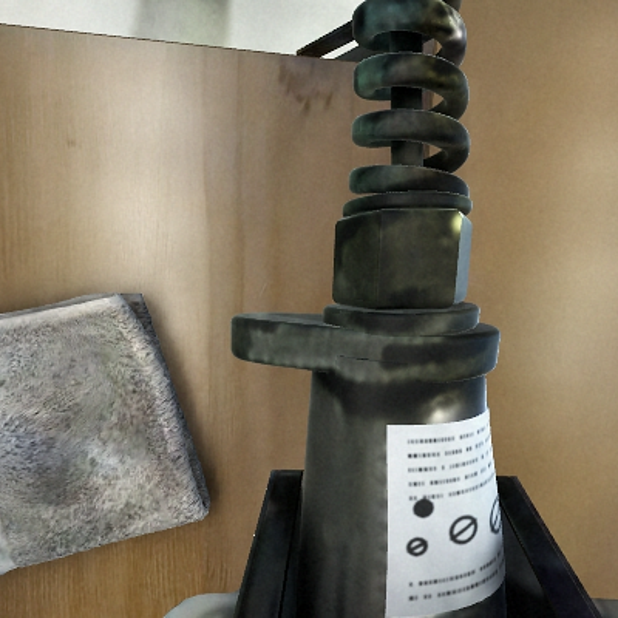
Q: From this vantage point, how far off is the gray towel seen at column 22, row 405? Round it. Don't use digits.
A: twenty-six centimetres
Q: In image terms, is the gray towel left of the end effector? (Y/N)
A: Y
